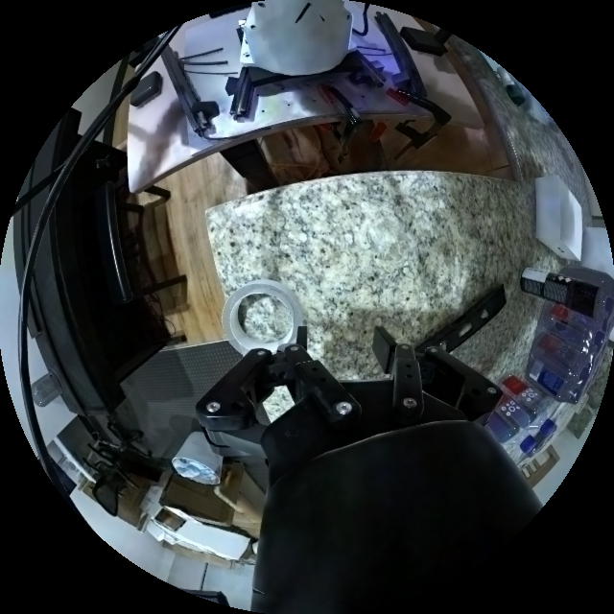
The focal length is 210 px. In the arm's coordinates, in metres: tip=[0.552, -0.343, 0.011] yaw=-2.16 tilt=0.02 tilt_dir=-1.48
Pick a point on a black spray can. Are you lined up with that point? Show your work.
Black spray can: pixel (547, 281)
Going straight down, the gripper lands at: (328, 303)
Gap right in the picture ≈ 0.375 m
Gap up in the picture ≈ 0.062 m
Picture right, in the arm's axes = (cos(yaw), sin(yaw)) = (cos(-2.16), sin(-2.16)) = (-0.556, -0.831)
Picture up, in the arm's axes = (-sin(yaw), cos(yaw)) = (0.831, -0.556)
Move = gap right * picture right + gap up * picture up = 0.375 * (-0.556, -0.831) + 0.062 * (0.831, -0.556) = (-0.157, -0.346) m
Target = tip + move = (0.552, -0.343) + (-0.157, -0.346) = (0.395, -0.689) m
Distance to move = sqrt((-0.157)^2 + (-0.346)^2) = 0.380 m
Lined up (within 0.02 m)? 0.380 >= 0.02, so no
